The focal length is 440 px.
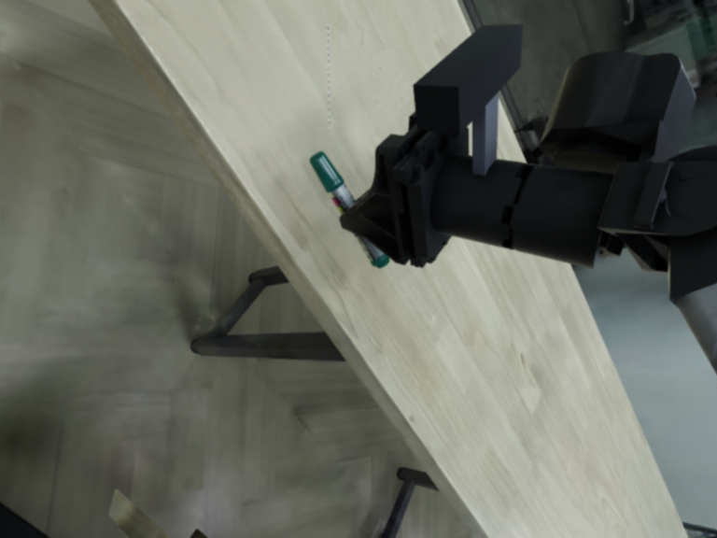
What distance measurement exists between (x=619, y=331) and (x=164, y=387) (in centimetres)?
184.8

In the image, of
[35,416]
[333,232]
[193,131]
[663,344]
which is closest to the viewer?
[193,131]

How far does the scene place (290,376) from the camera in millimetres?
1201

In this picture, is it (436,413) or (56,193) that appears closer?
(436,413)

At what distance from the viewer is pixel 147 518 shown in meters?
0.381

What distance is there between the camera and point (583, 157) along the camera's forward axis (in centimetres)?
27.6

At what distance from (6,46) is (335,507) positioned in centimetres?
133.0

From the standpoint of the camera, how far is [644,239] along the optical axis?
0.256 meters

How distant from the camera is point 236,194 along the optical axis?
1.245 feet

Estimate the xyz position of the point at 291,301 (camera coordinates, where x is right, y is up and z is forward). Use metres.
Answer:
(-0.188, -0.090, 1.235)

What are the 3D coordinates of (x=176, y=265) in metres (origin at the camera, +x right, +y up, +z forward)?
(-0.423, 0.007, 1.017)

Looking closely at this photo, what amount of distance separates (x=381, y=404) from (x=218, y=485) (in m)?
0.736

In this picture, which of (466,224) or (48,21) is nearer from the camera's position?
(466,224)

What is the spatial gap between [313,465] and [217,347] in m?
0.507

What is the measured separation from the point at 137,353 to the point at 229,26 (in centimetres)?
76.9

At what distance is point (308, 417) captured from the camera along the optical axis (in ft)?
4.020

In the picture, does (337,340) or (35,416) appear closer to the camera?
(337,340)

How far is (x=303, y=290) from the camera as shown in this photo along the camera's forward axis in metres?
0.418

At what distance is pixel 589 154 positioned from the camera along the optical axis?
270 millimetres

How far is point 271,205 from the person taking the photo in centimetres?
38.3

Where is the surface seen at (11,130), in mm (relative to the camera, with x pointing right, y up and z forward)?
(-662, 264, 823)

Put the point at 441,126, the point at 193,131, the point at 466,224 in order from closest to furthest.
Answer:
the point at 441,126 < the point at 466,224 < the point at 193,131

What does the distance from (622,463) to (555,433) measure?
0.318 meters
